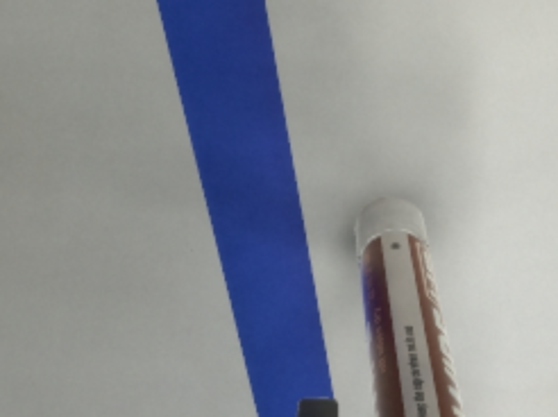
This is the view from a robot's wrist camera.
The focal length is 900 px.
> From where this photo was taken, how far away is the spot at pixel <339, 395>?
Roughly 265 millimeters.
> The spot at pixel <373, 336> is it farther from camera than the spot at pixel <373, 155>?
No.
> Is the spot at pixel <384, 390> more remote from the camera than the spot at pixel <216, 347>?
No.
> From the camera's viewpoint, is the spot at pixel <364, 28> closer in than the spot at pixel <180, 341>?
Yes.
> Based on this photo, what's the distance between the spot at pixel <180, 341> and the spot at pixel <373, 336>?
Roughly 83 millimeters.
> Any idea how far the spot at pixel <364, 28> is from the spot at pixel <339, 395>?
Roughly 112 millimeters.
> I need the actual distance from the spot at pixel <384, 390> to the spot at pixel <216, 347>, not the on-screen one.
Roughly 94 millimeters.
